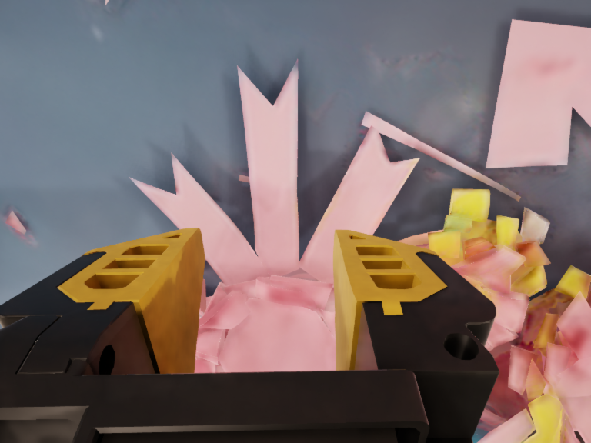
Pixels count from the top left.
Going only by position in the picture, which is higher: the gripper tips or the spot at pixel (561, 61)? The spot at pixel (561, 61).
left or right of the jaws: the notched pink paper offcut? Right.
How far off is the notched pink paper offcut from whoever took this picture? 192 millimeters.
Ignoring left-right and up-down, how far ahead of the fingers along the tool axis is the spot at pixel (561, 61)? 64 millimeters.
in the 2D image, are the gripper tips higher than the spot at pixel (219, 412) Yes.
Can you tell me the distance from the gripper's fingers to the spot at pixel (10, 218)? 175 millimeters.
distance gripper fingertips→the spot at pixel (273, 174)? 69 millimeters.
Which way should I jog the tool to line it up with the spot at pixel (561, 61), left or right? Right.
